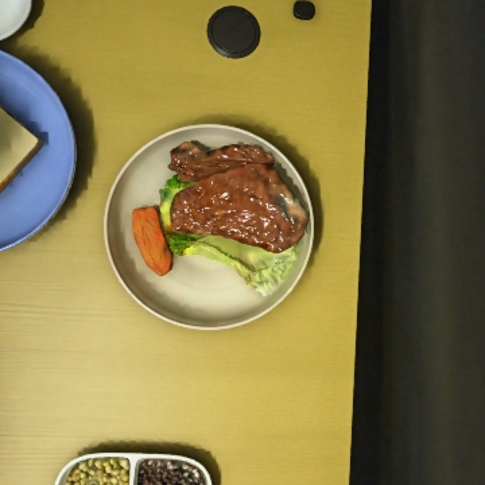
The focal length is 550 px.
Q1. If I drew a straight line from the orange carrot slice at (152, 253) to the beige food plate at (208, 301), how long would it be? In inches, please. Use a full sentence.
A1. In the real scene, the orange carrot slice at (152, 253) and the beige food plate at (208, 301) are separated by 2.9 in, point to point.

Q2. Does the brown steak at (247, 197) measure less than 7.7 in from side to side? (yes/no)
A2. yes

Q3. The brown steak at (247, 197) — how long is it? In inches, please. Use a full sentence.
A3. Measured end to end, the brown steak at (247, 197) is approximately 5.2 in.

